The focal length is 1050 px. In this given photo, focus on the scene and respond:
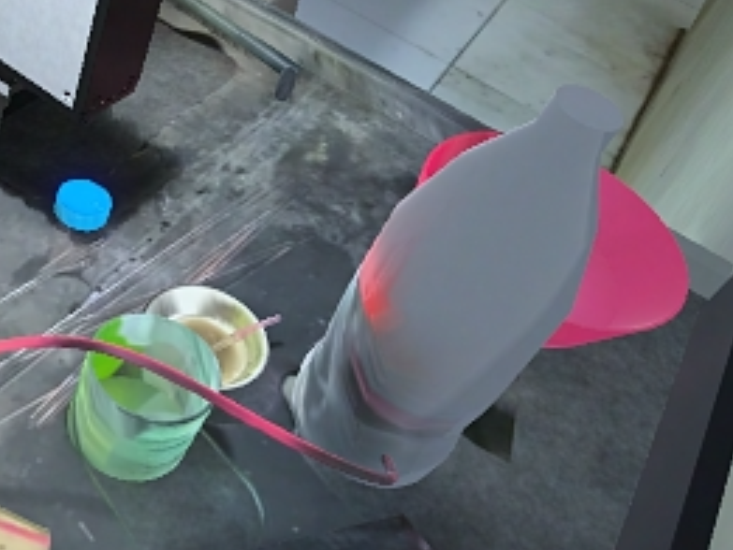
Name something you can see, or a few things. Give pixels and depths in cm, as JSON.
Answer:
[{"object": "grey plastic bottle", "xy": [411, 346], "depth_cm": 45.3}]

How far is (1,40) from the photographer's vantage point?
18.00 inches

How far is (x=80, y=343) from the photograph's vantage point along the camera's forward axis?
40.5cm

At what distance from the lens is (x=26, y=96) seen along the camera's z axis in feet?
2.01

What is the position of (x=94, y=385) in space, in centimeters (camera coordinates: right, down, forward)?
(-11.5, 4.8, 43.8)

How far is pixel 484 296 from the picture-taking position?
0.43 metres

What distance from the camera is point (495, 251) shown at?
0.42m

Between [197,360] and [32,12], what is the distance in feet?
0.57

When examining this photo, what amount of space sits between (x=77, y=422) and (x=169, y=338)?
0.06 m

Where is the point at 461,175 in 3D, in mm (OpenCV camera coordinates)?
(34, -39, 433)

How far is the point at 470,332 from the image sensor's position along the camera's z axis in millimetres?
440

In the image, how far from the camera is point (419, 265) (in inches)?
17.23

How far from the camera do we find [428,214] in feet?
1.44

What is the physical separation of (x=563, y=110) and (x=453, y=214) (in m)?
0.06

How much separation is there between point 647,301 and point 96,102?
0.36 metres
